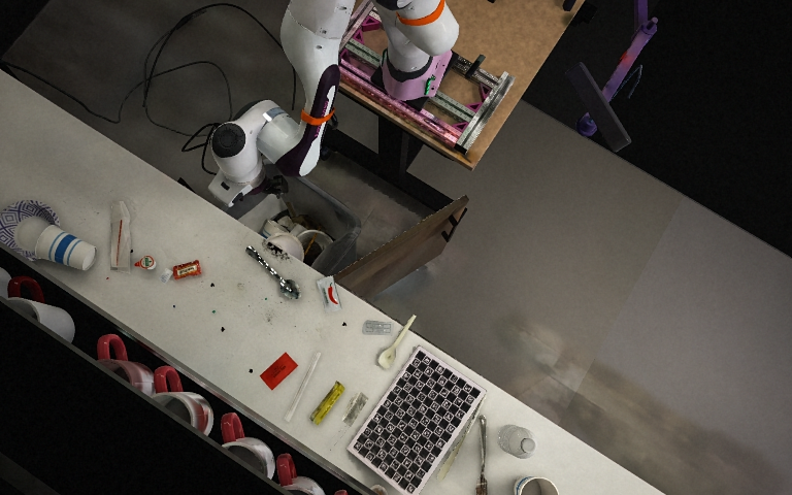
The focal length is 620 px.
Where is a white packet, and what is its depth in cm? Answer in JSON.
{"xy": [327, 285], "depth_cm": 156.1}
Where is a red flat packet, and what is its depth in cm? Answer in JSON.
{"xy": [277, 371], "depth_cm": 151.3}
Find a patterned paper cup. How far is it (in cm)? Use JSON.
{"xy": [61, 251], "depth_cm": 149.3}
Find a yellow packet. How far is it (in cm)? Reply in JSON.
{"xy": [321, 415], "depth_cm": 149.0}
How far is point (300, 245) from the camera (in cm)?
204.1
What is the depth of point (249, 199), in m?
2.01
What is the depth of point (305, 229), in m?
2.14
